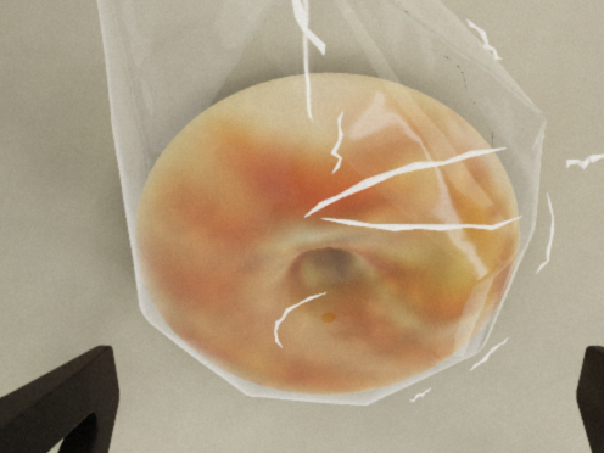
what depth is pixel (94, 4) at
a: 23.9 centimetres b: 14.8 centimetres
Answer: b
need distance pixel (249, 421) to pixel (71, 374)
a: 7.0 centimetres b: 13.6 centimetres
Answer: b
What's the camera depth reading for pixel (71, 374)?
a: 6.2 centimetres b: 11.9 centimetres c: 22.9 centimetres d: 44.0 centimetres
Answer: b
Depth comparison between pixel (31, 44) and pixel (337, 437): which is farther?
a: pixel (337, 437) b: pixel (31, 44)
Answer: a
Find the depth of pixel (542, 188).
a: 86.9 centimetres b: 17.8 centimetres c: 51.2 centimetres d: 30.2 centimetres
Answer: b
